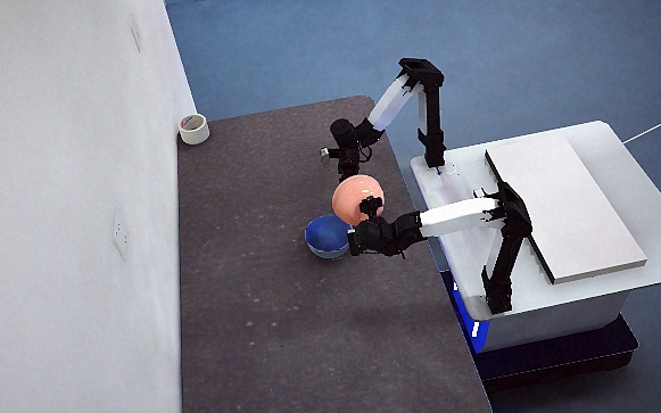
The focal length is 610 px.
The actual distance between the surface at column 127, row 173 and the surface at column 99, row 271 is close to 0.4 meters.
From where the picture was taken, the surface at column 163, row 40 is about 2.4 meters away.
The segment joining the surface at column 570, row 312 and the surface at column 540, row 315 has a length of 0.1 meters.
